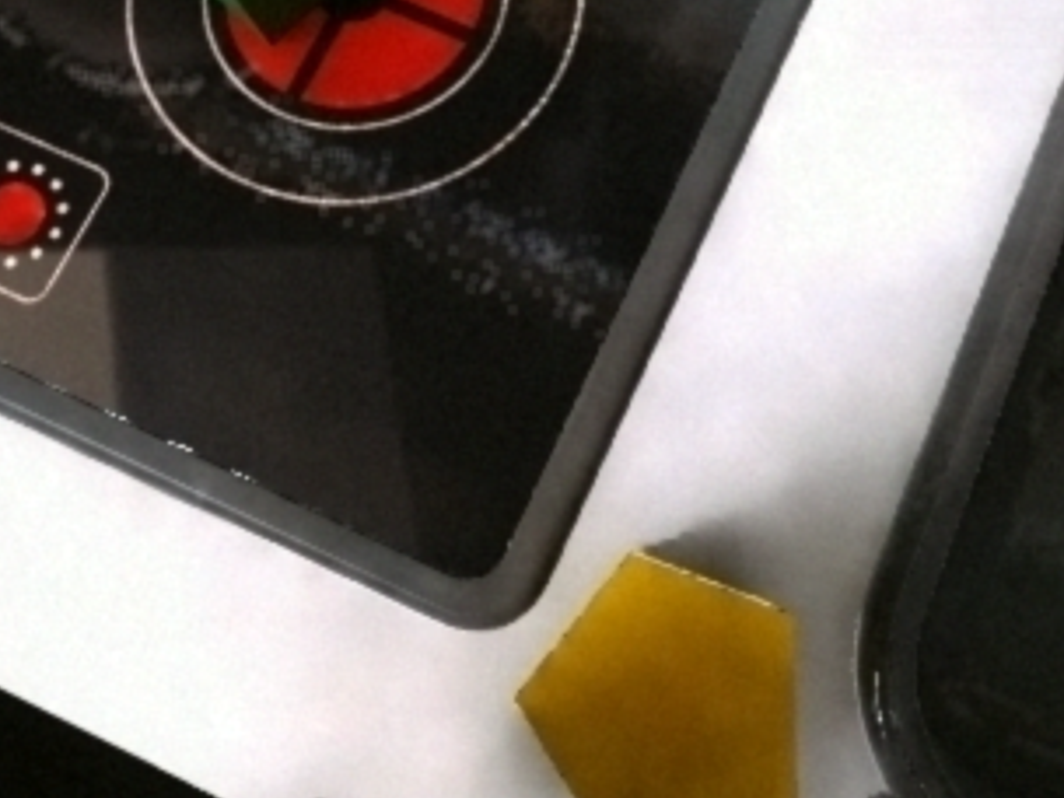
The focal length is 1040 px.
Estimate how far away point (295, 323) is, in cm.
19.2
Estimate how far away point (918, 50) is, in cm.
20.7
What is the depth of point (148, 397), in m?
0.189
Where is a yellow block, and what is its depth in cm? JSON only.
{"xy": [642, 691], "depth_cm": 14.3}
